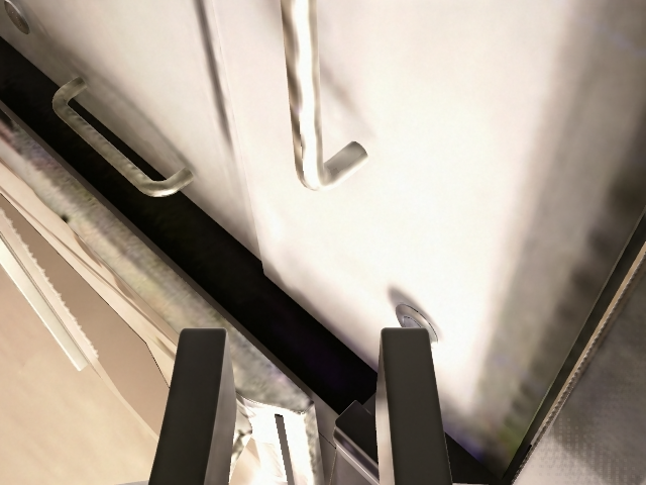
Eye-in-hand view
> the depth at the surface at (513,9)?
6.4 inches
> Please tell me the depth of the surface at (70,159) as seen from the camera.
18.4 inches
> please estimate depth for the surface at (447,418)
13.4 inches
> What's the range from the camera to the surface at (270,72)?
10.3 inches
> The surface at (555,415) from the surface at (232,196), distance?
8.4 inches
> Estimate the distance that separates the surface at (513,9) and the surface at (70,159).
14.4 inches
